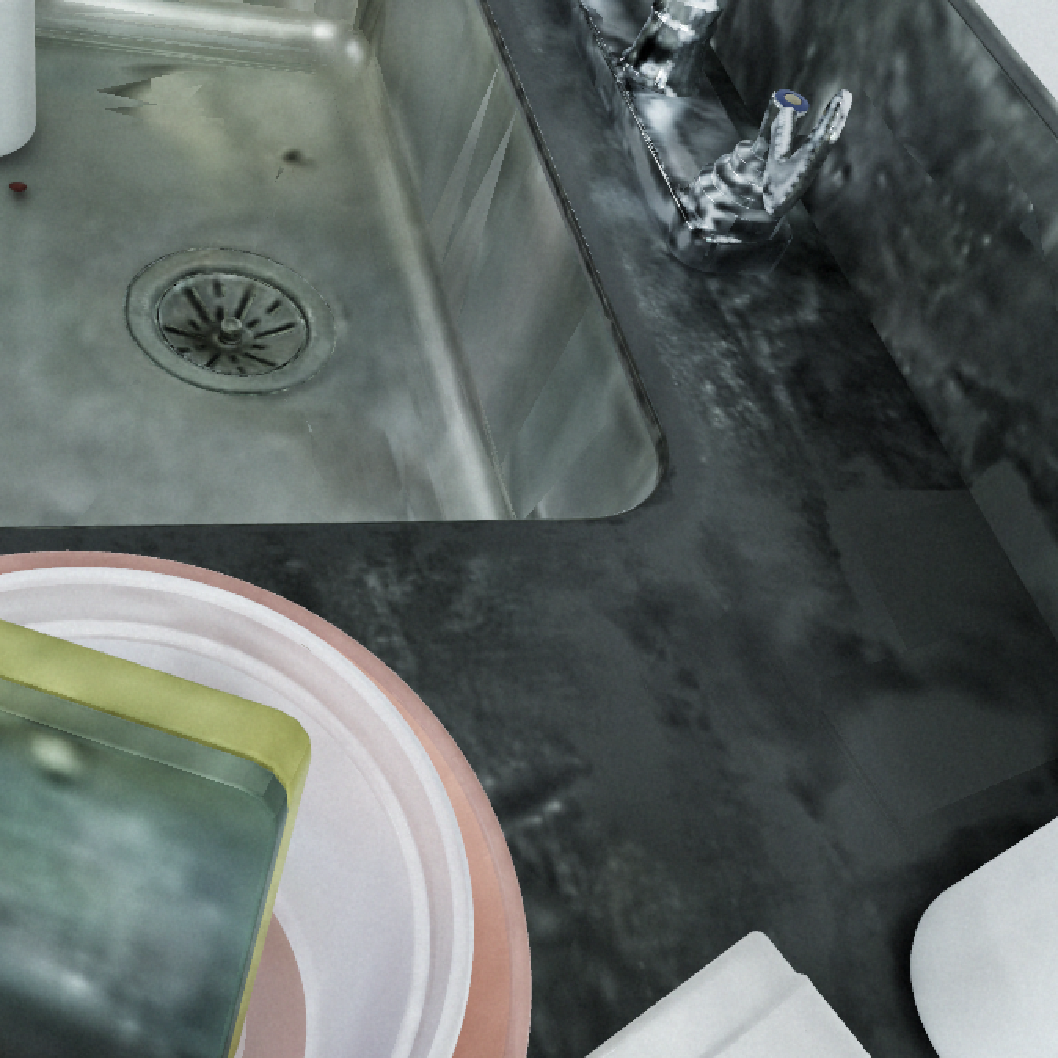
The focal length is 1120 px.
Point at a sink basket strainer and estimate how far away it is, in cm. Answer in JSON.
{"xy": [204, 325], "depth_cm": 62.5}
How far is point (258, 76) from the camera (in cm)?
73.3
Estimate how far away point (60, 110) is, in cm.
67.1
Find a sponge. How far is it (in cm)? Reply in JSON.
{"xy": [18, 815], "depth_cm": 17.4}
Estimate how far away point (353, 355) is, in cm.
61.7
